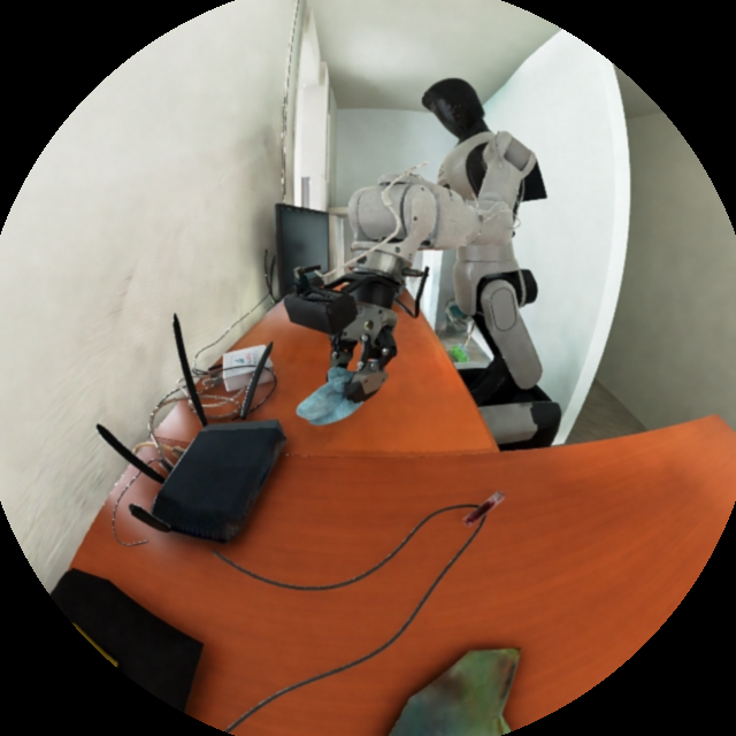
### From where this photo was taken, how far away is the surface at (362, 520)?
0.238 metres

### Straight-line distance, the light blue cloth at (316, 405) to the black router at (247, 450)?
0.099 metres

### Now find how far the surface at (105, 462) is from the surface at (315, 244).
0.944 metres

